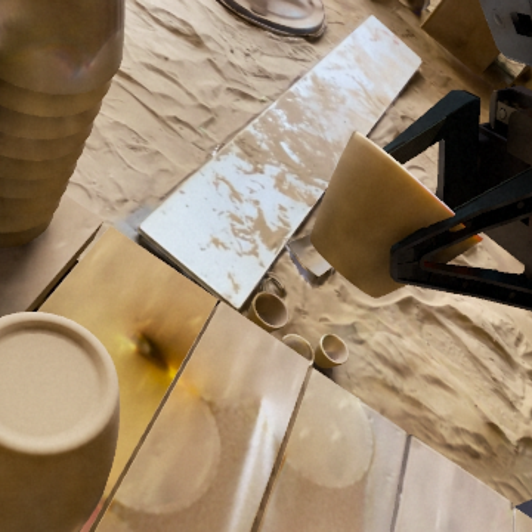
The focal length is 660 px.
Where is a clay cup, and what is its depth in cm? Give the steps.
Position in the image: (373, 194)
Edge pixels: (336, 270), (406, 170)
Size in pixels = sqrt((406 - 336)^2 + (270 - 170)^2) = 122 px
Actual size ≈ 5.0 cm
Distance from the camera = focal length * actual size / size in pixels = 660 * 5.0 / 122 = 27.0 cm
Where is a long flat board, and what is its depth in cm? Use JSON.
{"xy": [222, 234], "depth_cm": 112.0}
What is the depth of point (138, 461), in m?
0.309
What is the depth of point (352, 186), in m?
0.261
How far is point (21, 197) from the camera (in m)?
0.305
